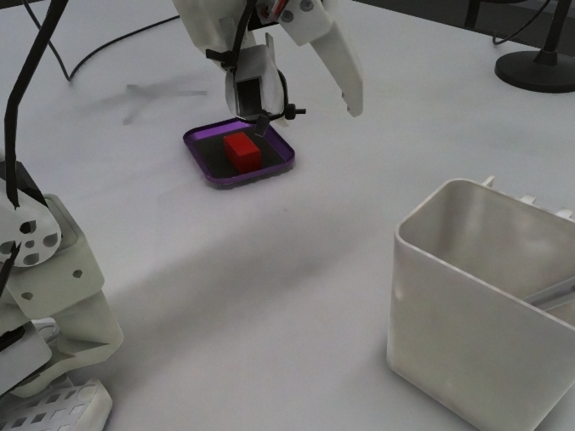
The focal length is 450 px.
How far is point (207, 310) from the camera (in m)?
0.30
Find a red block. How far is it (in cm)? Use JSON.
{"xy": [250, 162], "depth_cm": 40.5}
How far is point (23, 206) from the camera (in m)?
0.16
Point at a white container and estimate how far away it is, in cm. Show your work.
Position in the image: (501, 259)
Edges: (427, 394), (552, 211)
Apparent size = sqrt((552 - 427)**2 + (394 - 211)**2) = 222 px
True size ~ 11.1 cm
Depth = focal length * true size / apparent size = 450 * 11.1 / 222 = 22.5 cm
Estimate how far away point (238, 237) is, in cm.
35.0
